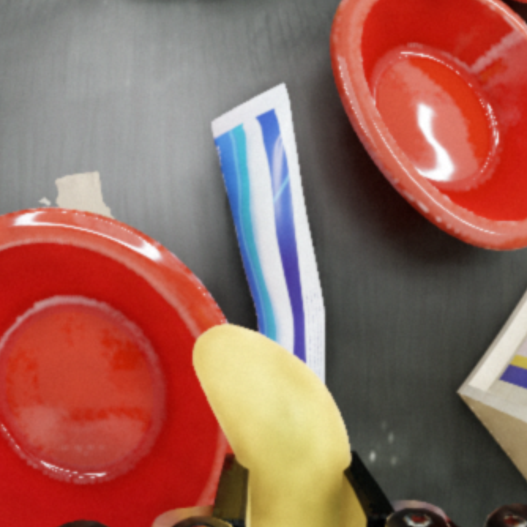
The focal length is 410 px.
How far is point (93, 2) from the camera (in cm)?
17.7
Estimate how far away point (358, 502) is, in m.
0.078
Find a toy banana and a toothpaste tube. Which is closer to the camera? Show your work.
Toy banana: pixel (269, 390), depth ≈ 8.8 cm
Toothpaste tube: pixel (248, 179), depth ≈ 17.3 cm
Compare the depths: 8.8 < 17.3
Closer to the camera: toy banana
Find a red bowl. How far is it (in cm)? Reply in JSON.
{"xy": [463, 78], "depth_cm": 21.6}
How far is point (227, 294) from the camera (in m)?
0.208
